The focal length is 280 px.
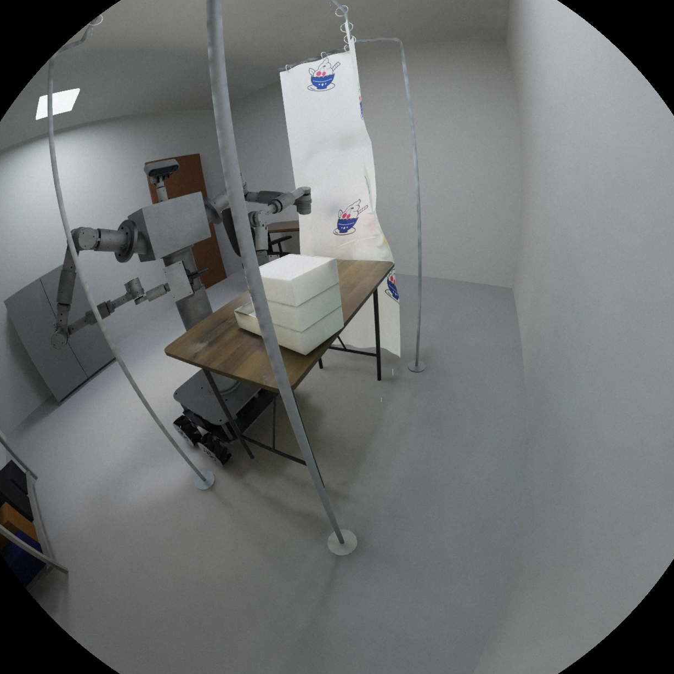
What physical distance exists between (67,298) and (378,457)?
4.860 feet

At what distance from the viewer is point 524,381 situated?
1.496 m

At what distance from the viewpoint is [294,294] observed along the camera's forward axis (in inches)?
25.89

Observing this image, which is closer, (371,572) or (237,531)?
(371,572)

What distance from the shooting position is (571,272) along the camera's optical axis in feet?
2.800

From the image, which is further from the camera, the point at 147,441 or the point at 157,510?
the point at 147,441

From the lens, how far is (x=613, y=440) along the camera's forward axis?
0.380m

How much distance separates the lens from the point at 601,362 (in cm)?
53.2

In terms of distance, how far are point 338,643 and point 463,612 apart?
45.4 centimetres

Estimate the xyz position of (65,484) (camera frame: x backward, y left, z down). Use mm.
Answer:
(-1035, 1859, 1006)

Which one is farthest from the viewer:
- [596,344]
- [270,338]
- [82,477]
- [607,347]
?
[82,477]

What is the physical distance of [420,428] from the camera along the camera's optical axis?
1.359 meters

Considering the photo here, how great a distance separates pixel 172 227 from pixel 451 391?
1.672 meters

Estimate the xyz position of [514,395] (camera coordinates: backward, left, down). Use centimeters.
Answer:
(-141.9, -107.5, 35.7)

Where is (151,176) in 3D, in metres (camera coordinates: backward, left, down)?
(-0.788, 0.732, -0.629)

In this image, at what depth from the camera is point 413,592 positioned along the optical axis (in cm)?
67.8

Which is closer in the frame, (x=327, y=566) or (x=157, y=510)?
(x=327, y=566)

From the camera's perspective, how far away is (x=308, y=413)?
1555mm

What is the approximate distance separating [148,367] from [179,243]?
5.825 feet

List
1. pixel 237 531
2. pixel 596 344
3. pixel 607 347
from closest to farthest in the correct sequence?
1. pixel 607 347
2. pixel 596 344
3. pixel 237 531

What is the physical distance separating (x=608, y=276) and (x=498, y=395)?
1.085 meters

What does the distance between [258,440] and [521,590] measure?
1.411m

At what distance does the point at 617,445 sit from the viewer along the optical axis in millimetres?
358
